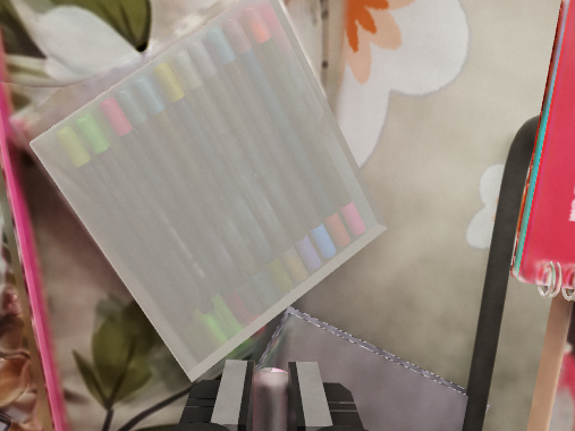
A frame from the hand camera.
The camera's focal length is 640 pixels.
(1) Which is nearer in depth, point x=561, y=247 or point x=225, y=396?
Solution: point x=225, y=396
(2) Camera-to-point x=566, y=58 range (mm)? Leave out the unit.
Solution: 196
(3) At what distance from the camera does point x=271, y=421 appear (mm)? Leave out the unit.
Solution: 149
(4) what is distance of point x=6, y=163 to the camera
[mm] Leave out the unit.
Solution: 330
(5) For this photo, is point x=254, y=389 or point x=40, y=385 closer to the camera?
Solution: point x=254, y=389
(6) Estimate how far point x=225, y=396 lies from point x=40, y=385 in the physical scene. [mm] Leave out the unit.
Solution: 284
